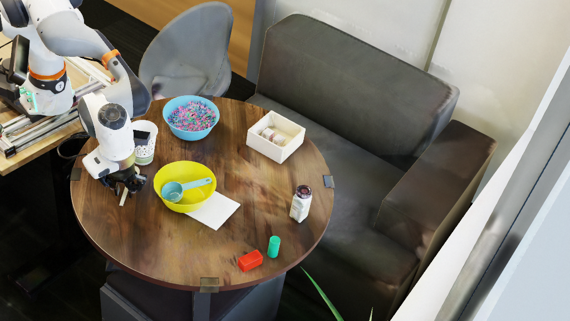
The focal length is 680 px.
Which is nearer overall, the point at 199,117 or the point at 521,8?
the point at 199,117

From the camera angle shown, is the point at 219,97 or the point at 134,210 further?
the point at 219,97

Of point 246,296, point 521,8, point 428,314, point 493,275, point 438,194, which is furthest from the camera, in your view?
point 521,8

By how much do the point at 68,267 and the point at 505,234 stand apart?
1933mm

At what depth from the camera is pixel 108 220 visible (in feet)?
6.037

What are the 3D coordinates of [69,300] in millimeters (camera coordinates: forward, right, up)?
(2839, -899, -583)

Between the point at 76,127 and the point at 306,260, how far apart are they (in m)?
1.072

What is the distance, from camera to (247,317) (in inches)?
94.53

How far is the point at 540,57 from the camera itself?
2.988 meters

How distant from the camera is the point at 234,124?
2.191 m

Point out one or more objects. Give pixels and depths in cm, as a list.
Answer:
- wooden box [283, 127]: 217.8 cm
- blue bowl [181, 100]: 215.7 cm
- teal measuring scoop [175, 192]: 193.1 cm
- red block [249, 262]: 176.6 cm
- seasoning jar [298, 214]: 190.8 cm
- green cylinder block [275, 239]: 179.4 cm

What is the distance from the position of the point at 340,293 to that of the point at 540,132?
1630mm

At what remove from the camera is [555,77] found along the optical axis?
258.3 centimetres

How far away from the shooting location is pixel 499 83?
316.6 cm

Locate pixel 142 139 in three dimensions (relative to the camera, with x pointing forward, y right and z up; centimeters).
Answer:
(179.0, -37.5, 5.6)

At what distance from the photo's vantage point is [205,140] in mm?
2118

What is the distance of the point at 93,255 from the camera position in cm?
302.1

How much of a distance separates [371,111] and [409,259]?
0.701 m
